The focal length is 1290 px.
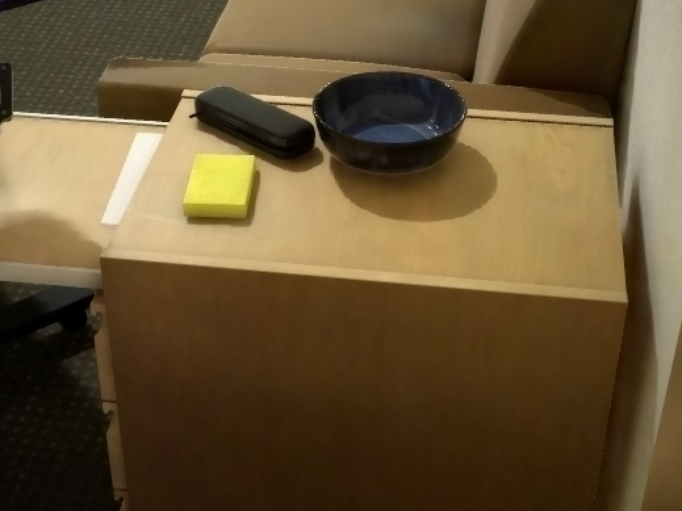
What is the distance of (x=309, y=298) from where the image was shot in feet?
4.523

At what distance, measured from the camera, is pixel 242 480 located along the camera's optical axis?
1547 mm

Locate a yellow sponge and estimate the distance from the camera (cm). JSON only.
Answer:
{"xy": [214, 195], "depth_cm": 146.1}

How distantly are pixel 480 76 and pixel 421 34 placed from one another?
0.322 meters

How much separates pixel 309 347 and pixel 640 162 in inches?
19.42

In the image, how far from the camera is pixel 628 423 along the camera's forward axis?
1.494 m

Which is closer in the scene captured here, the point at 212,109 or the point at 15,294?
the point at 212,109

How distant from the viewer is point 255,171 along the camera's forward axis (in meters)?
1.540

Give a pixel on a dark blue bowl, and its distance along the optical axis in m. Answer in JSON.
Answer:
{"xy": [402, 139], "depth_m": 1.580}

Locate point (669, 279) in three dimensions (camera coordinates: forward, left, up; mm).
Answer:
(1296, -328, -24)

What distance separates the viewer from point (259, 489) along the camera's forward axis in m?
1.552

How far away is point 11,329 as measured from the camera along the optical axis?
230.9 centimetres

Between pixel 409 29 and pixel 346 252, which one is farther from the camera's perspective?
pixel 409 29

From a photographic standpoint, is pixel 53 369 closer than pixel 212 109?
No

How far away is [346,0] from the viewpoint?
2.659 m

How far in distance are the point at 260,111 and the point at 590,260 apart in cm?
45.7

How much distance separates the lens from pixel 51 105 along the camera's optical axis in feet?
10.405

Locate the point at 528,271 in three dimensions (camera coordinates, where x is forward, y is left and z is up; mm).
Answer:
(1375, -199, -17)

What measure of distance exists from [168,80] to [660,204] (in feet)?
2.454
